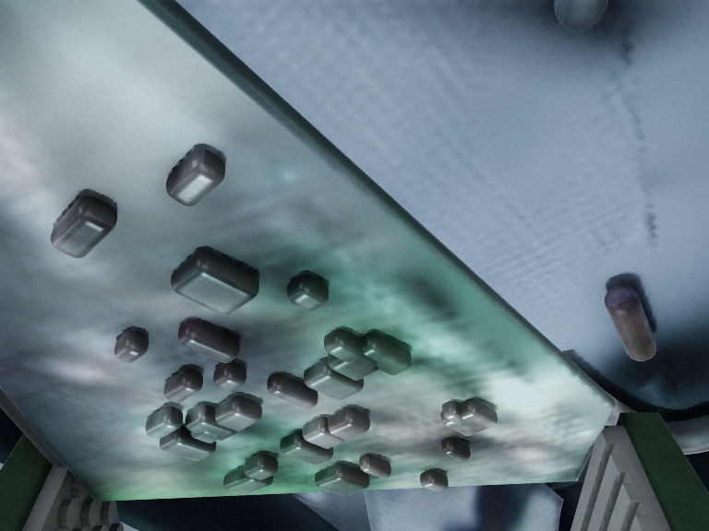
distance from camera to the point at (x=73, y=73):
3 cm
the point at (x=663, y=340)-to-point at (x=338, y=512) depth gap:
12 cm
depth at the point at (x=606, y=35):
10 cm
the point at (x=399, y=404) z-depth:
7 cm
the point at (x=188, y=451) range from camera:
7 cm
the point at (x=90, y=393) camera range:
6 cm
